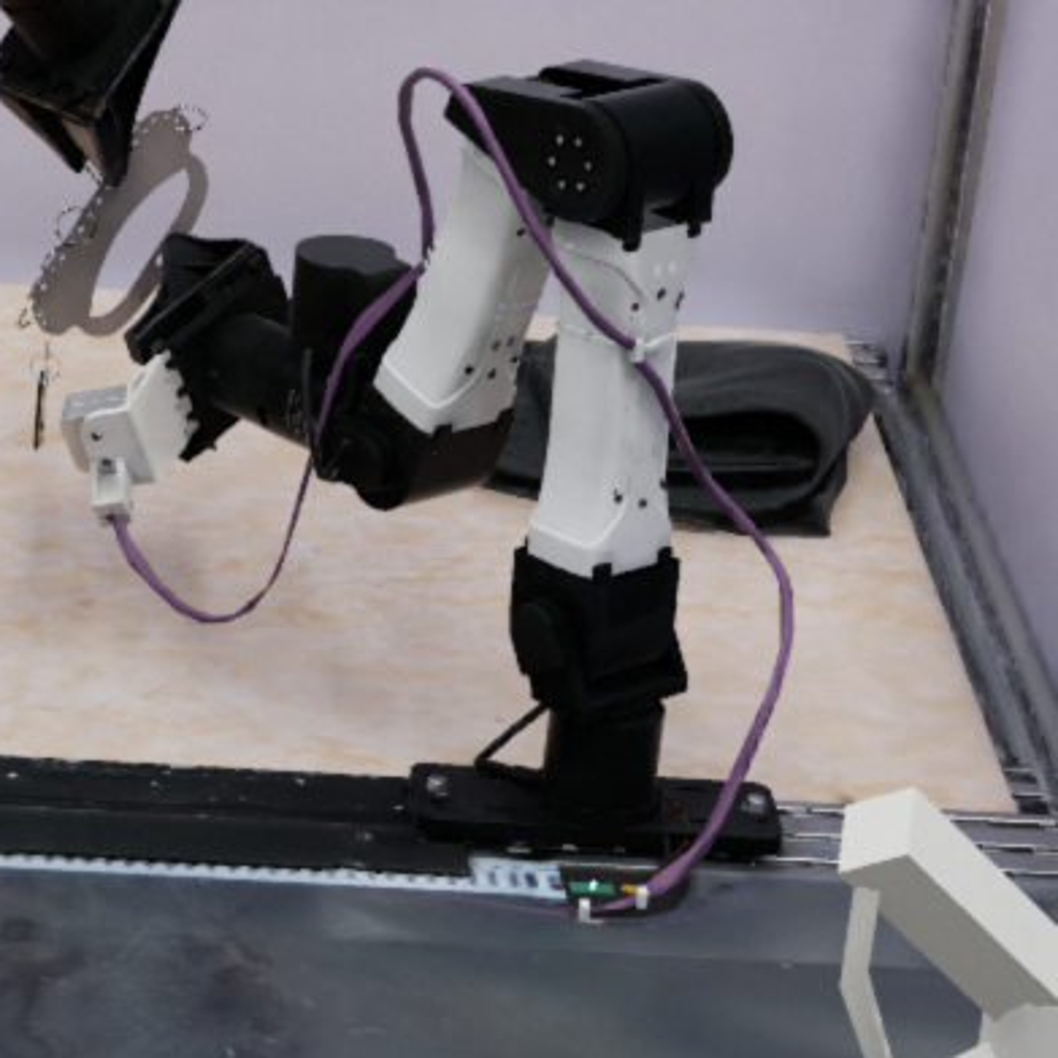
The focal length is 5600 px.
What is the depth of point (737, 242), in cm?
378.3
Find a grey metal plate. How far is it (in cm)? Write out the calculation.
Location: (71, 293)
Opposite edges: (82, 329), (172, 108)
Apparent size = sqrt((172 - 82)^2 + (329 - 108)^2) = 239 px
True size ≈ 14.0 cm
Depth = focal length * true size / apparent size = 5600 * 14.0 / 239 = 328.0 cm
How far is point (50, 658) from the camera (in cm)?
322.2
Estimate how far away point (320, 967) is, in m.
2.91
